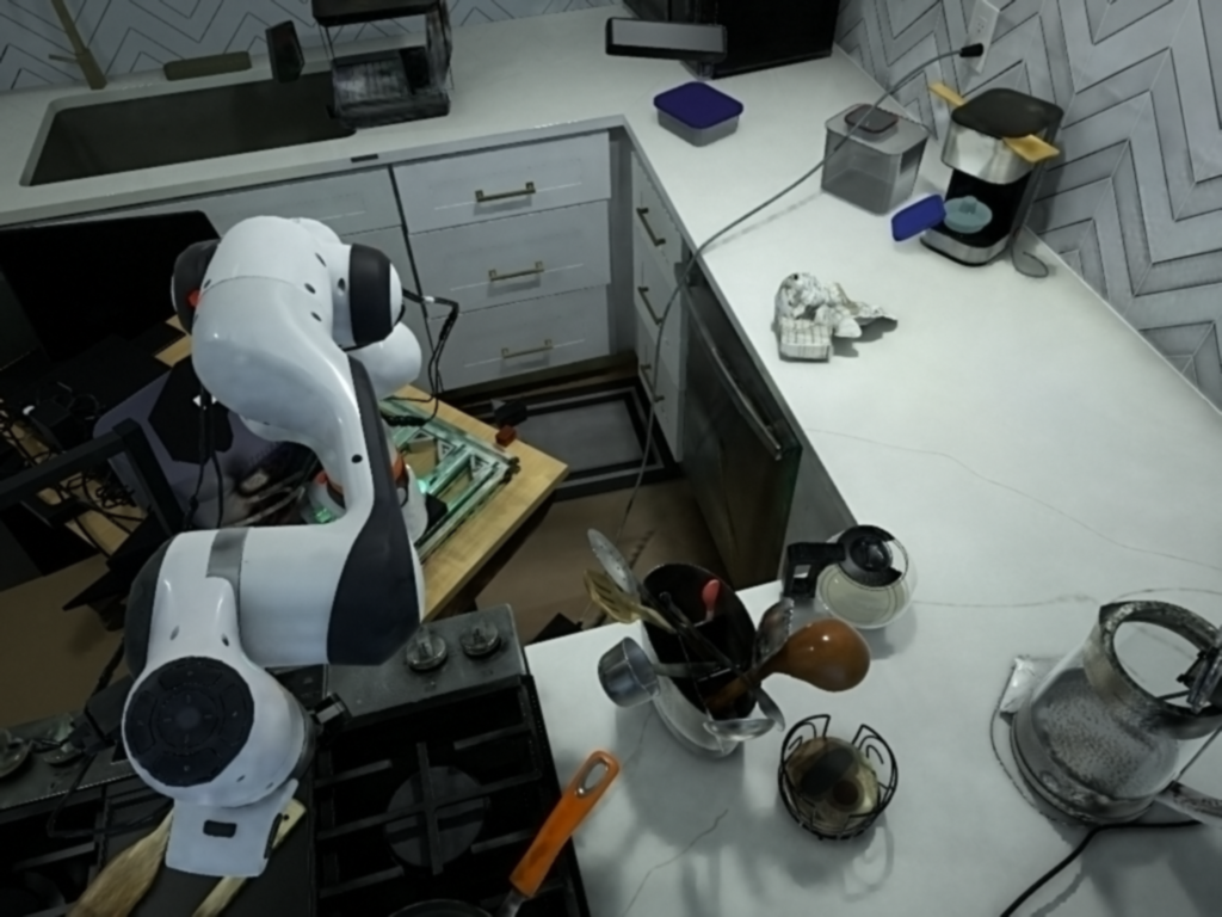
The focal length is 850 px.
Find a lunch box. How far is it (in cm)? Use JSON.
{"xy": [680, 112], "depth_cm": 192.9}
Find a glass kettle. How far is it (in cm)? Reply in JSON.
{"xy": [1156, 706], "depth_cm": 78.8}
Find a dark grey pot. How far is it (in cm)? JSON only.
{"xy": [559, 822], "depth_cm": 79.3}
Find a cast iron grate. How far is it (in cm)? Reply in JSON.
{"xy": [432, 804], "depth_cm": 95.4}
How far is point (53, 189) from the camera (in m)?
1.91
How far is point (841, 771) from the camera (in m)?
0.96
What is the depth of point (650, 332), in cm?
227.9
